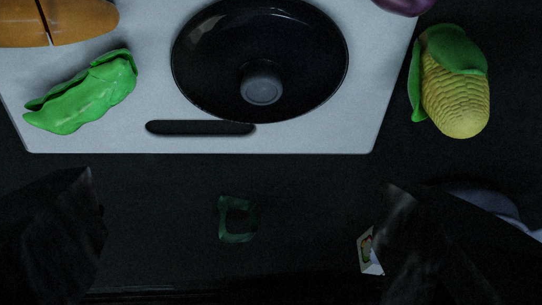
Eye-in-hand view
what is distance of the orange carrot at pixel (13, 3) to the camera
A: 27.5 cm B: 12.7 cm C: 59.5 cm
A: 27.5 cm

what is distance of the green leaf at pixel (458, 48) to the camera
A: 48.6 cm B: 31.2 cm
B: 31.2 cm

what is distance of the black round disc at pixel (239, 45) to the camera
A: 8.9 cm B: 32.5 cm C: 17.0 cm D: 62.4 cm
B: 32.5 cm

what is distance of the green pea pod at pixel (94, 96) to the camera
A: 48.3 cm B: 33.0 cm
B: 33.0 cm

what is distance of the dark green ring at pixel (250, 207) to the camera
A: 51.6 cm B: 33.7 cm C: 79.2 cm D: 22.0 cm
A: 51.6 cm

